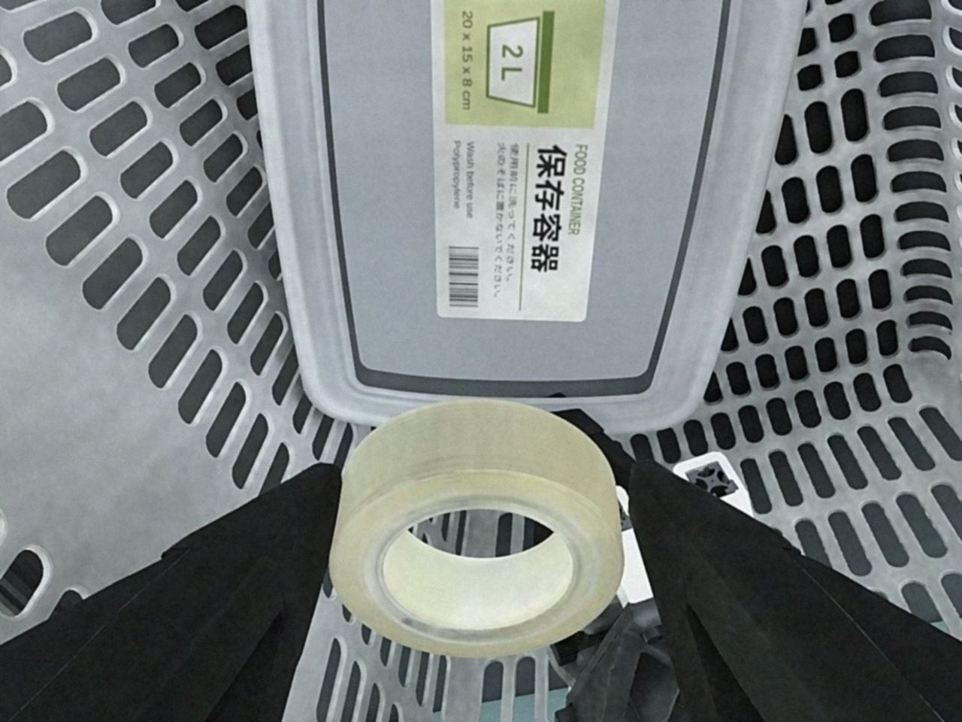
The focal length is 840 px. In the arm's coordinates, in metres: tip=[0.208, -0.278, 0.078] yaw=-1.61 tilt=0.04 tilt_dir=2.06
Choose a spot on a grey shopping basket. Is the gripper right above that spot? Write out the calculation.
Grey shopping basket: pixel (85, 398)
Spot straight below the gripper: (497, 107)
Offset right in the image ≈ -0.111 m
Offset up in the image ≈ -0.055 m
Image right, in the arm's axes = (cos(yaw), sin(yaw)) = (cos(-1.61), sin(-1.61)) = (-0.039, -0.999)
Image up, in the arm's axes = (-sin(yaw), cos(yaw)) = (0.999, -0.039)
Move = offset right · image right + offset up · image up = -0.111 · (-0.039, -0.999) + (-0.055) · (0.999, -0.039) = (-0.051, 0.113) m
New position = tip + move = (0.208, -0.278) + (-0.051, 0.113) = (0.157, -0.165) m
Distance to move = √((-0.051)² + 0.113²) = 0.124 m
Lined up (within 0.02 m)? 0.124 ≥ 0.02, so no
